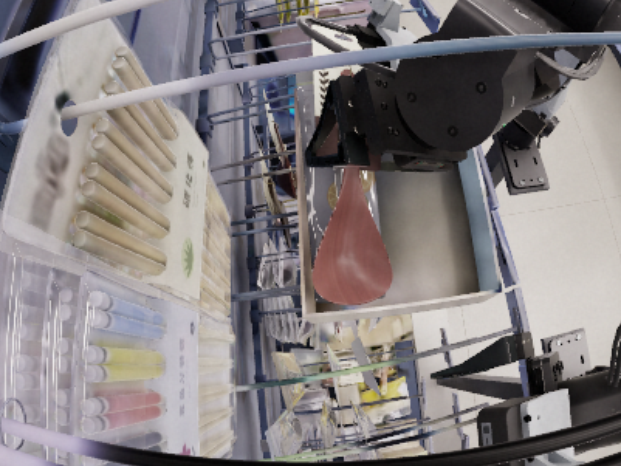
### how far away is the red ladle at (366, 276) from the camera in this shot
15.1 inches.

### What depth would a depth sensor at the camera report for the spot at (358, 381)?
51.4 inches.

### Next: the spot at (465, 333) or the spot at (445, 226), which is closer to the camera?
The spot at (445, 226).

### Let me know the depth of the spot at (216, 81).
5.4 inches.

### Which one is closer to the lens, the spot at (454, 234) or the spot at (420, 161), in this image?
The spot at (420, 161).

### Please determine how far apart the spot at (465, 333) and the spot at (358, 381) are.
19.2 inches.

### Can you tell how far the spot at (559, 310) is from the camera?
59.3 inches.

